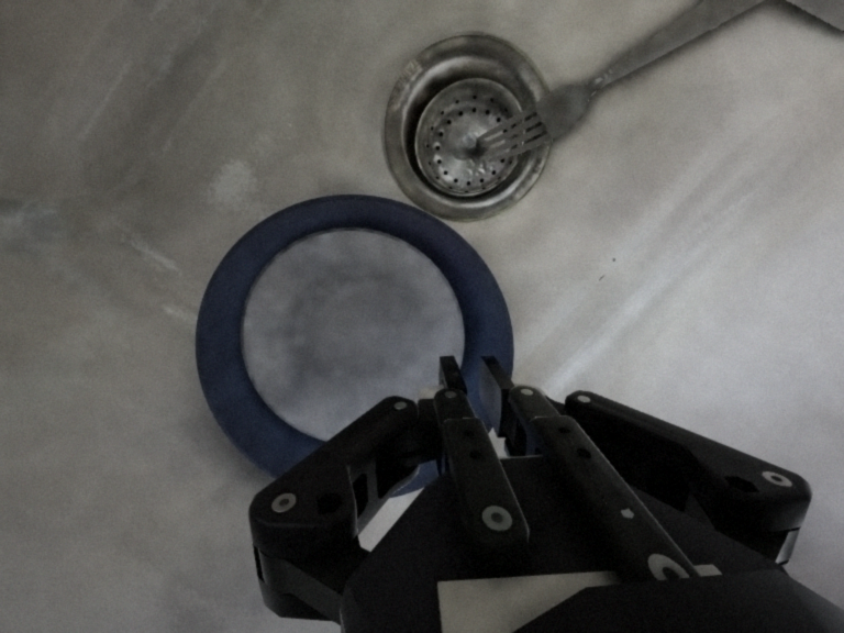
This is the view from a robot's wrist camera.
**Need the left-right offset of the large fork at (x=708, y=15) wrt the fingertips. No need to be exact. Tell me briefly.**
Around 15 cm to the right.

**Where is point (x=236, y=86) relative to my fingertips, in my own frame? No need to be exact. Tell me briefly.**
13 cm to the left, 16 cm up and 10 cm forward, relative to the hand.

**As viewed from the wrist camera, by how much is the large fork at (x=708, y=15) above or below the gripper's line? No need to be exact. Tell me briefly.**
That's 19 cm up, gripper frame.

**Tool tip moves 10 cm along its heading. Still short of the large fork at (x=708, y=15) afterwards? (yes/no)**
No.

**Which is nearer to the fingertips of the gripper, point (x=597, y=301) or point (x=108, y=10)? Tell me briefly.**
Pretty sure it's point (x=597, y=301).

